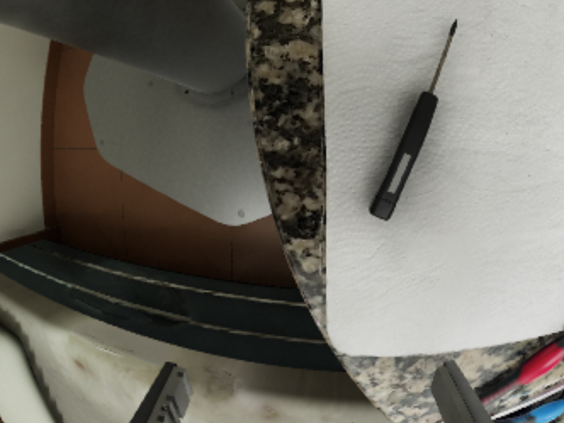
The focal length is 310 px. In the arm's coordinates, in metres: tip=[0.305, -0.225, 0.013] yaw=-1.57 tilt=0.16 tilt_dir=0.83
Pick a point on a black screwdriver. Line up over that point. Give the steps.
Black screwdriver: at (408, 145)
Spot straight below the gripper: (324, 297)
Error right in the image: about 0.035 m
Error up in the image: about 0.074 m
Image right, in the arm's axes = (cos(yaw), sin(yaw)) = (cos(-1.57), sin(-1.57)) = (0.001, -1.000)
Image up, in the arm's axes = (-sin(yaw), cos(yaw)) = (1.000, 0.001)
Move = error right * image right + error up * image up = 0.035 * (0.001, -1.000) + 0.074 * (1.000, 0.001) = (0.074, -0.035) m
New position = tip + move = (0.305, -0.225) + (0.074, -0.035) = (0.379, -0.260) m
Length of the move = sqrt(0.074^2 + (-0.035)^2) = 0.082 m
Lined up to begin with (within 0.02 m)? 0.082 >= 0.02, so no
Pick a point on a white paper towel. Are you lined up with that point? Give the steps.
White paper towel: at (476, 218)
Spot straight below the gripper: (324, 297)
Error right in the image: about 0.071 m
Error up in the image: about 0.041 m
Image right, in the arm's axes = (cos(yaw), sin(yaw)) = (cos(-1.57), sin(-1.57)) = (0.001, -1.000)
Image up, in the arm's axes = (-sin(yaw), cos(yaw)) = (1.000, 0.001)
Move = error right * image right + error up * image up = 0.071 * (0.001, -1.000) + 0.041 * (1.000, 0.001) = (0.041, -0.071) m
New position = tip + move = (0.305, -0.225) + (0.041, -0.071) = (0.346, -0.296) m
Length of the move = sqrt(0.041^2 + (-0.071)^2) = 0.082 m
Lined up (within 0.02 m)? 0.082 >= 0.02, so no
